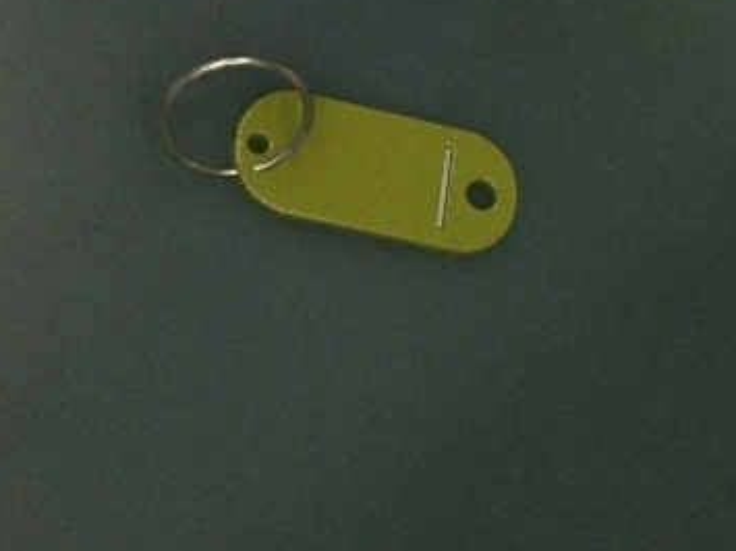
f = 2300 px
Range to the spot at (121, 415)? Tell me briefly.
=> Somewhere near 372 mm.
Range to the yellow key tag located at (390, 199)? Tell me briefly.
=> Somewhere near 393 mm.
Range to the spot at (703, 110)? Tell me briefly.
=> Somewhere near 419 mm.
